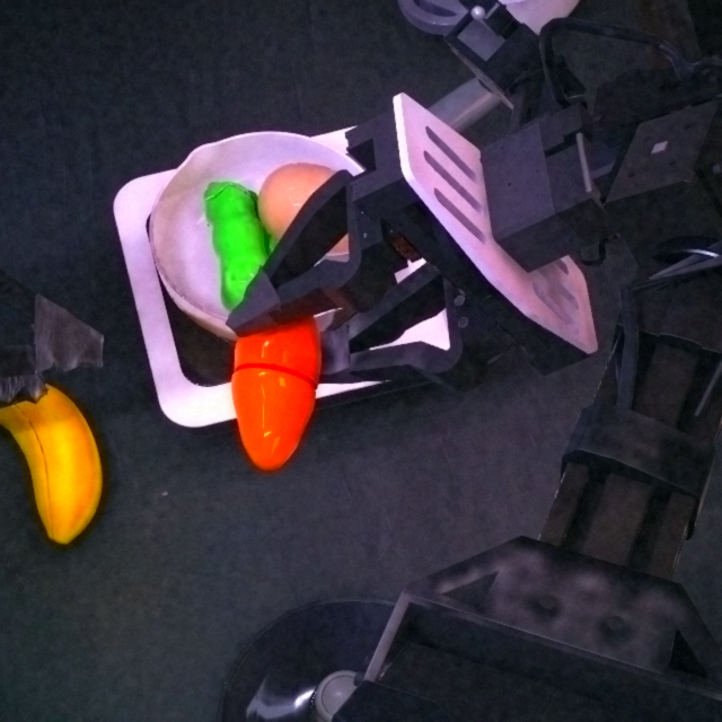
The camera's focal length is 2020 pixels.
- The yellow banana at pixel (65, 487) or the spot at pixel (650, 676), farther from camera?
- the yellow banana at pixel (65, 487)
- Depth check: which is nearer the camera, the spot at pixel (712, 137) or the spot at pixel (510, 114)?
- the spot at pixel (712, 137)
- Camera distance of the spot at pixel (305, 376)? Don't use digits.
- thirty-two inches
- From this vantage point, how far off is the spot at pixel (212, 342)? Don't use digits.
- thirty-nine inches
